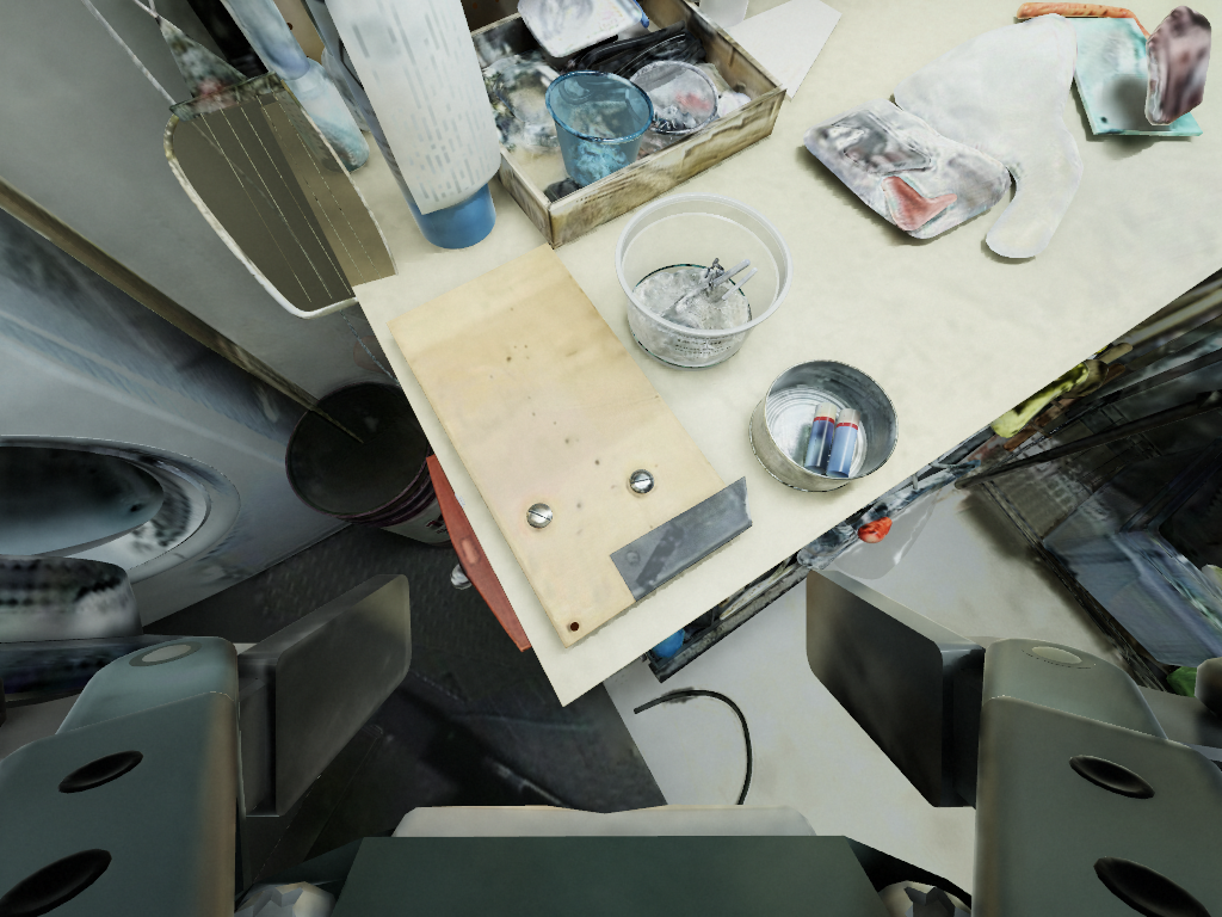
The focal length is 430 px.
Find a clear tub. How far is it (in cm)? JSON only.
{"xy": [702, 268], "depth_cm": 35.3}
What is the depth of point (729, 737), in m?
1.048
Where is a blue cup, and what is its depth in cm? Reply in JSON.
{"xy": [609, 127], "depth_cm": 37.2}
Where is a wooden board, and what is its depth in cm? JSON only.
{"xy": [584, 414], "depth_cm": 29.7}
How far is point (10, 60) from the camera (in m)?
0.350
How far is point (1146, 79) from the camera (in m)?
0.422
